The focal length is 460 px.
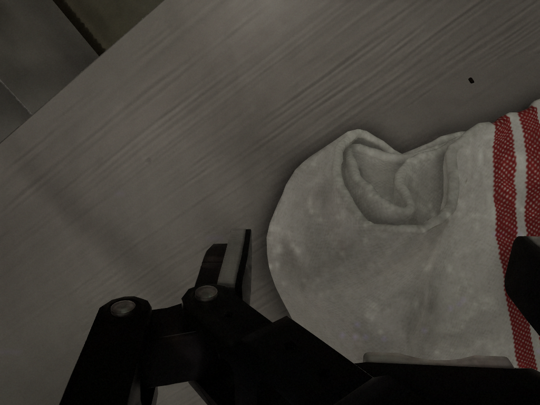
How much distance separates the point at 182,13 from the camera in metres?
0.19

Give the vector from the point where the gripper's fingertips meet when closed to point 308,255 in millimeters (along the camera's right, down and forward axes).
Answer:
(-22, 6, 6)

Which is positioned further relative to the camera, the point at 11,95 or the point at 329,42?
the point at 11,95

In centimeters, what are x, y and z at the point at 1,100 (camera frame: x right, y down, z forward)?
(-34.6, -13.1, 59.9)

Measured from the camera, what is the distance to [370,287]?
0.17 metres

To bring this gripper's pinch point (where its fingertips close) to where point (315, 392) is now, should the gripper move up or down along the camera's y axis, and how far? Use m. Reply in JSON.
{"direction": "down", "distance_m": 0.018}

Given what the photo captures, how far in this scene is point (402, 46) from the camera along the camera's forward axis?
0.20 meters

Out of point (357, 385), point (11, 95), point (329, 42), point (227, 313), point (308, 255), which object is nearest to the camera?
point (357, 385)

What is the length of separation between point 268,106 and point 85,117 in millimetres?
83

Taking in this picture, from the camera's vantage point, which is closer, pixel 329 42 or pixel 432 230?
pixel 432 230

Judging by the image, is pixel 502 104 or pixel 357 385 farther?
pixel 502 104

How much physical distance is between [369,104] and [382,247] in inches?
3.21

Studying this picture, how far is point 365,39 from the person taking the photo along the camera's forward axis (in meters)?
0.20

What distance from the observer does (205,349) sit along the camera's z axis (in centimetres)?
10.8

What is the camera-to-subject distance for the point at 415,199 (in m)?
0.19

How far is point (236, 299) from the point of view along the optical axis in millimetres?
109

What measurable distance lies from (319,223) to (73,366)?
0.18m

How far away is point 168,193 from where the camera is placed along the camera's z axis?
0.735 ft

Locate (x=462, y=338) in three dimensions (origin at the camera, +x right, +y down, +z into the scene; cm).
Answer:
(8.5, 6.0, 20.4)

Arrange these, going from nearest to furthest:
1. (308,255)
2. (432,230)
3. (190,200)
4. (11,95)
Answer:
(432,230) → (308,255) → (190,200) → (11,95)

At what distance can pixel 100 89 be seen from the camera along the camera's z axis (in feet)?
0.68

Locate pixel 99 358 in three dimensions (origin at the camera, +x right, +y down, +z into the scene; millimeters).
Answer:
(-33, 30, 90)

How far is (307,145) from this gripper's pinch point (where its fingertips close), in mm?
64

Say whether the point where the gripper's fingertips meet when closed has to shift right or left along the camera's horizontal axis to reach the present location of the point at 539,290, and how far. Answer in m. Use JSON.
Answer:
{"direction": "right", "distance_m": 0.041}

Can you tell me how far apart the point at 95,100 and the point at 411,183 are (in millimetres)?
142

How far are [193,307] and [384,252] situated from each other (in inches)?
2.80
